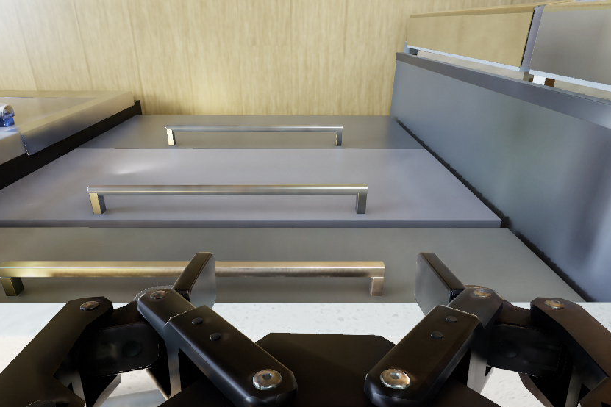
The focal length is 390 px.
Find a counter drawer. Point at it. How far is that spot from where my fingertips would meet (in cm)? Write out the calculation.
Where the fingertips would meet: pixel (312, 263), depth ≈ 18.0 cm
Counter drawer: pixel (295, 136), depth ≈ 82.7 cm
Forward = object depth - fingertip depth = 82.7 - 18.0 = 64.7 cm
Right of the fingertips ≈ -1.1 cm
Down from the fingertips ≈ -18.2 cm
Distance = √(forward² + right² + down²) = √(64.7² + (-1.1)² + (-18.2)²) = 67.2 cm
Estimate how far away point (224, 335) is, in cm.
9.3
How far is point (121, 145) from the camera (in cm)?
76.1
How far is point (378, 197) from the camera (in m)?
0.527
